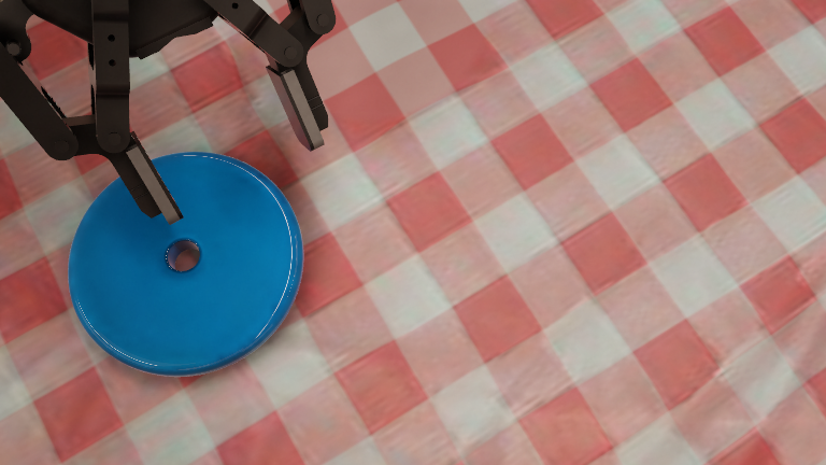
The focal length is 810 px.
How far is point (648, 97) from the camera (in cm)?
41.6
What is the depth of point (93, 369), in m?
0.37
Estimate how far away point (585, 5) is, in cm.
43.4
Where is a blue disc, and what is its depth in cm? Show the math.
Pixel: (132, 282)
Edges: (79, 321), (292, 208)
Size in the image = √((292 - 79)² + (321 - 208)²) = 241 px
Physical size ≈ 10.6 cm
Distance from the camera = focal length · physical size / size in the image = 810 · 10.6 / 241 = 35.6 cm
